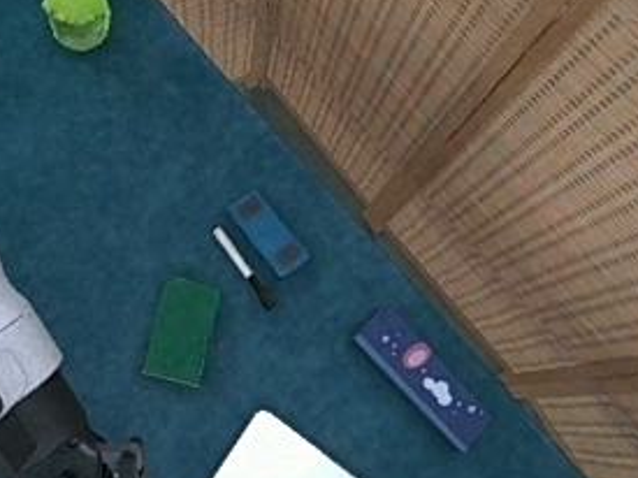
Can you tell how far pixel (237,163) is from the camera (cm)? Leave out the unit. 72.4
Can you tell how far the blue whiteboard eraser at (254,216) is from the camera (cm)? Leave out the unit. 68.5
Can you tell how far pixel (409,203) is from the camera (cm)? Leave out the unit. 129.8
